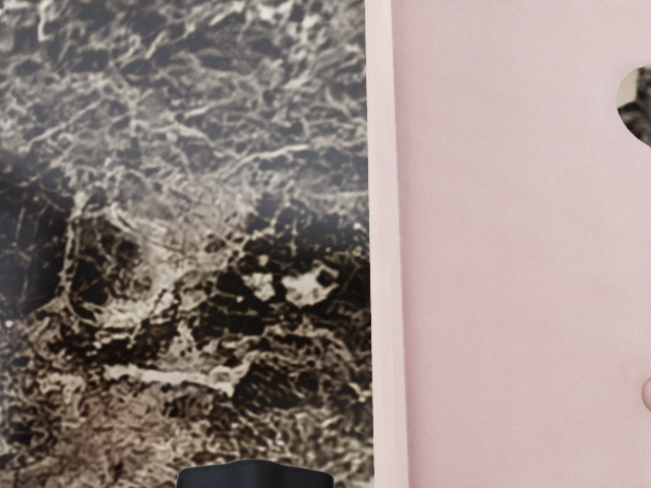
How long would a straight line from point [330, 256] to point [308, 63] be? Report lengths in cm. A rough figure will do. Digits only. 6
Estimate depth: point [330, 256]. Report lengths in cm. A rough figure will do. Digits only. 22
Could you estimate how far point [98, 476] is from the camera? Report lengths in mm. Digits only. 215
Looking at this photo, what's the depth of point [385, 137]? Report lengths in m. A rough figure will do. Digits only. 0.08
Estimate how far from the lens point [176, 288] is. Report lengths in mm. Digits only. 223
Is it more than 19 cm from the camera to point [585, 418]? nope
